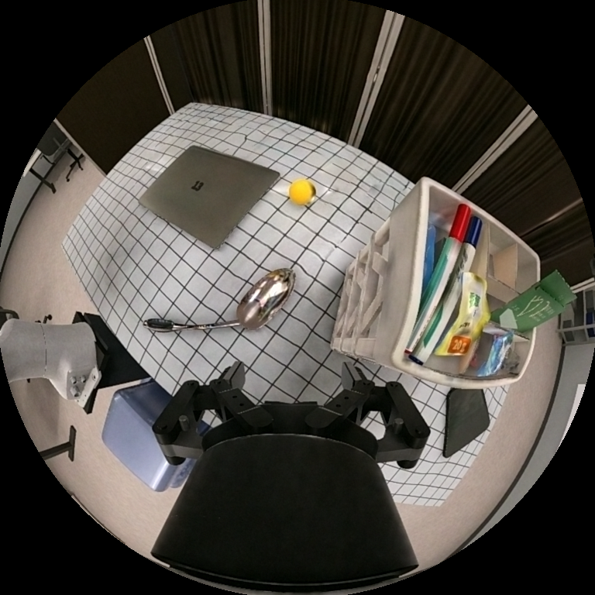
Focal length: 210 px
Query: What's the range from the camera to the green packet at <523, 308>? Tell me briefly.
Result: Looks like 11.2 cm.
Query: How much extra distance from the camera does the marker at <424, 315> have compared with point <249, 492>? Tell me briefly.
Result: The marker at <424, 315> is farther by 10.6 cm.
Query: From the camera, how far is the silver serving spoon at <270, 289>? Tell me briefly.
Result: Depth: 34.9 cm.
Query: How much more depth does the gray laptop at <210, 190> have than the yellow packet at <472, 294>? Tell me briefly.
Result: I'd say 24.8 cm.
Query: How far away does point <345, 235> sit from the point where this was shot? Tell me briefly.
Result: Maybe 38.0 cm.
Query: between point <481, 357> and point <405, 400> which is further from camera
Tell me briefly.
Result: Point <481, 357> is further away.
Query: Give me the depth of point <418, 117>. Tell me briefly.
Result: Close to 41.3 cm.
